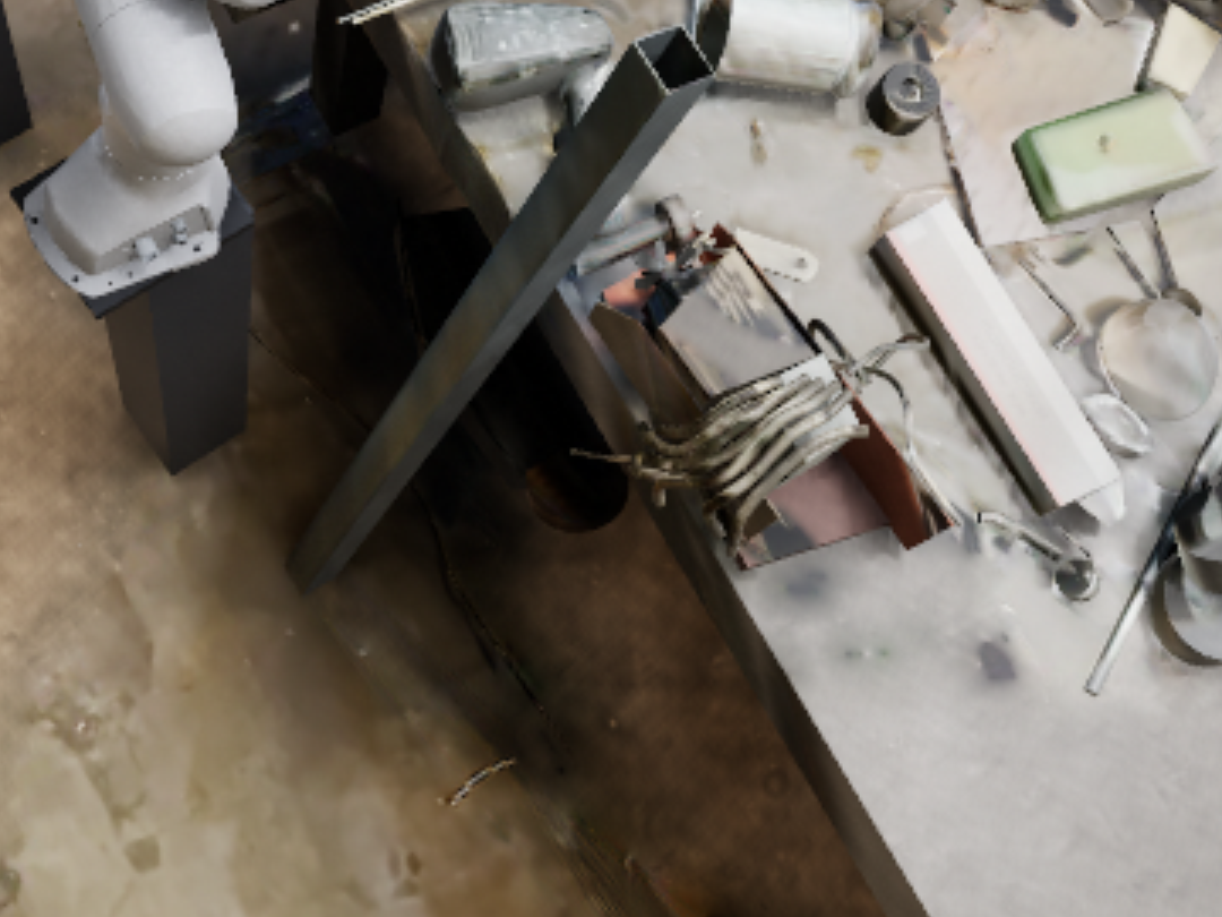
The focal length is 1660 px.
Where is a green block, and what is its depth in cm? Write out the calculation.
Location: (1165, 137)
Edge pixels: (1025, 181), (1197, 129)
Size in pixels = sqrt((1197 - 1025)^2 + (181 - 129)^2) = 180 px
True size ≈ 21.2 cm
Distance from the camera = focal length * true size / size in pixels = 1660 * 21.2 / 180 = 195.5 cm
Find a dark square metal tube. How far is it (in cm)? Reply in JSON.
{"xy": [622, 140], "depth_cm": 151.0}
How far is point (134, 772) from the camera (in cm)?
250.8
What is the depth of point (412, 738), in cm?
256.9
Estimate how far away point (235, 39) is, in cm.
280.7
